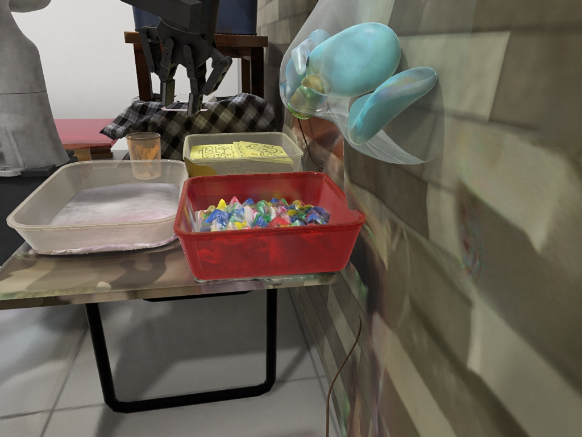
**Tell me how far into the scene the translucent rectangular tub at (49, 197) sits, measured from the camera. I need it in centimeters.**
56.0

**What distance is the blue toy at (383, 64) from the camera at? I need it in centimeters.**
25.8

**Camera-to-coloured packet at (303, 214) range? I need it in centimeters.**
51.9

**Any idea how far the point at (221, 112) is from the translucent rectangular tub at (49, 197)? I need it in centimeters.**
37.1

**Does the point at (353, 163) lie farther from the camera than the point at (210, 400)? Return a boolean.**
false

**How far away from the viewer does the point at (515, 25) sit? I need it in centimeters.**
21.3

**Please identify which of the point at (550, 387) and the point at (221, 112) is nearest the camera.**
point at (550, 387)

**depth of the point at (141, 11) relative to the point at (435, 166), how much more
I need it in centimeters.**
51.3

